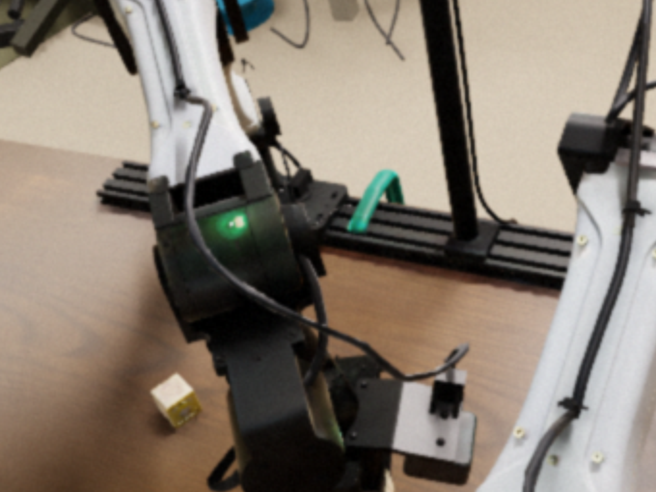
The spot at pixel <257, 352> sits 53.9cm from the camera.
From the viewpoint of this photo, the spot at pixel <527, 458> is 42.2cm away.
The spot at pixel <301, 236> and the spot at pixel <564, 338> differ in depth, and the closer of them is the spot at pixel <564, 338>.
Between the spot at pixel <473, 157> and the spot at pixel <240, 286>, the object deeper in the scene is the spot at pixel <473, 157>.
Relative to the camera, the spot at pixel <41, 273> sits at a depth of 110.6cm.
